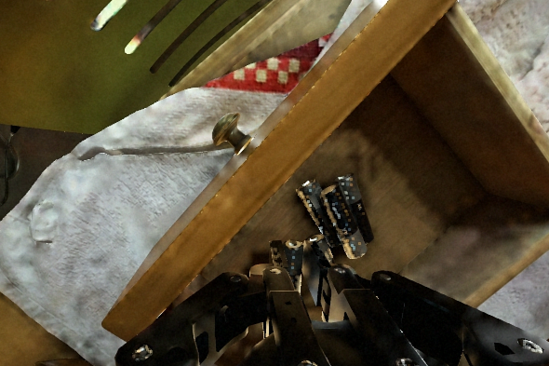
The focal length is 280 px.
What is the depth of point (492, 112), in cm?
12.7
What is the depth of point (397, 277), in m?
0.122
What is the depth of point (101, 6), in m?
0.204
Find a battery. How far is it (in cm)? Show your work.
Position in the image: (354, 243)
Endpoints: (327, 187), (360, 256)
Span in pixels = sqrt((360 - 327)**2 + (256 - 187)**2) = 76 px
Actual span ~ 4.9 cm
Distance from the camera = focal length * actual span / span in pixels = 280 * 4.9 / 76 = 18.1 cm
